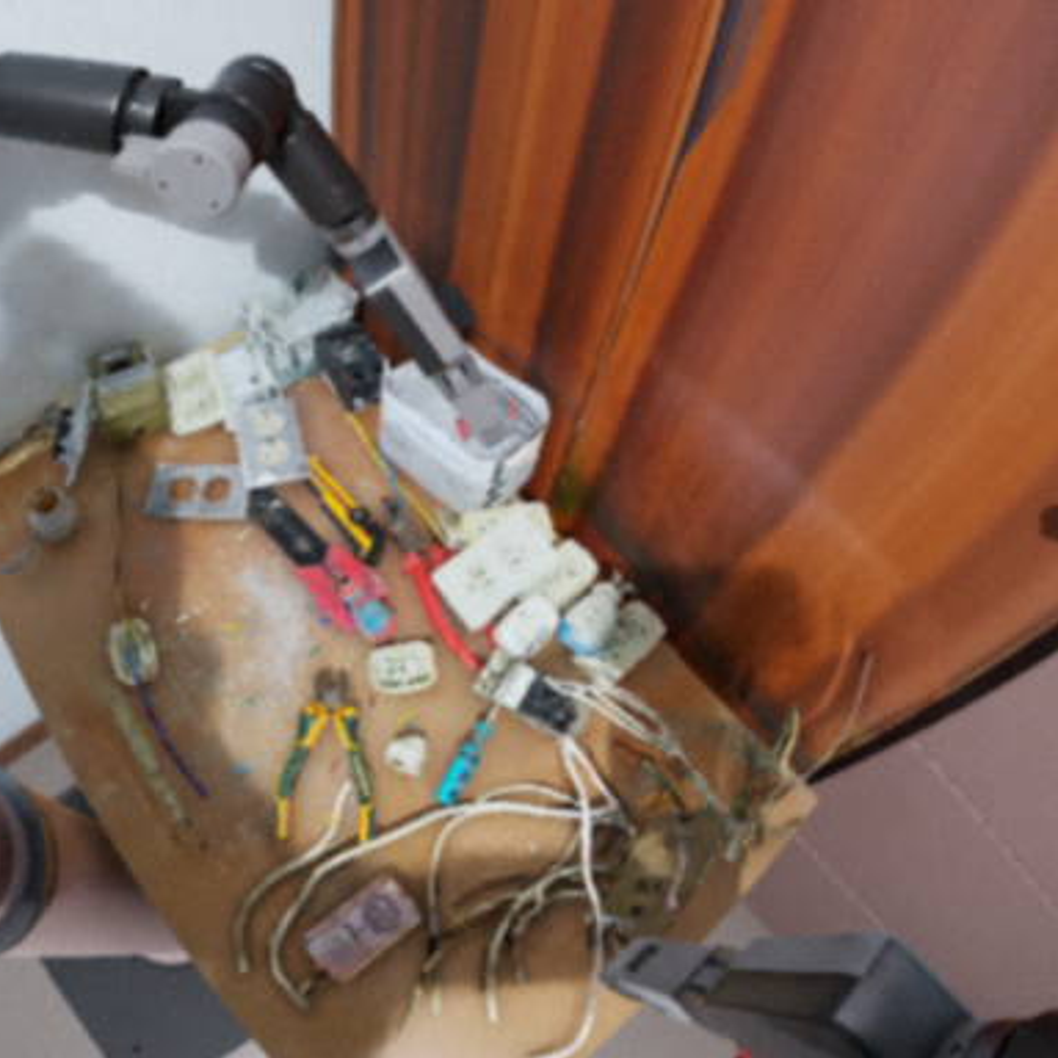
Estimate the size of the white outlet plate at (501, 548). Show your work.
Physical size ≈ 11.3 cm
Edges: (450, 604), (541, 534)
Apparent size = √((541 - 450)² + (604 - 534)²) = 115 px
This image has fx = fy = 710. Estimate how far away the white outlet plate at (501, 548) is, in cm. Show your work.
Depth = focal length × physical size / apparent size = 710 × 11.3 / 115 = 69.8 cm
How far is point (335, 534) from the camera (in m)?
0.73
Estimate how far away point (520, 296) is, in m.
0.70
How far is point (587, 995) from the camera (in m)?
0.51
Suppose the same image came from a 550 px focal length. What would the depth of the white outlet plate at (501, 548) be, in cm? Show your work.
Depth = focal length × physical size / apparent size = 550 × 11.3 / 115 = 54.0 cm
